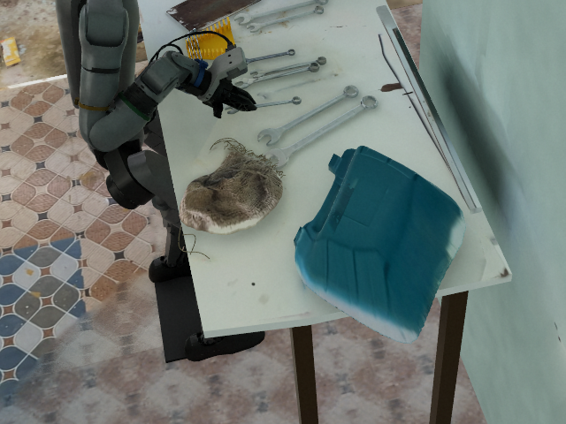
Q1. For this image, is the teal plastic tool case at column 368, row 239 less than 11ft away from the camera?
1: No
2: Yes
A1. 2

Q2. Estimate the camera's range to the wrench at column 256, row 26.
1: 4.2ft
2: 2.6ft
3: 6.8ft
4: 1.6ft
A2. 3

Q3. i need the depth for the spot at pixel column 179, row 290
1: 22.5ft
2: 8.6ft
3: 5.3ft
4: 13.9ft
A3. 2

Q4. Give me the range from the camera to the brown burlap rag at column 239, row 174.
1: 12.3ft
2: 4.0ft
3: 5.9ft
4: 8.5ft
A4. 3

Q5. In this picture, how far from the camera is the spot at pixel column 305, row 344?
1: 6.0ft
2: 11.8ft
A5. 1

Q6. 10ft: is the spot at pixel column 199, row 42 farther than that from the camera?
1: Yes
2: No
A6. 2

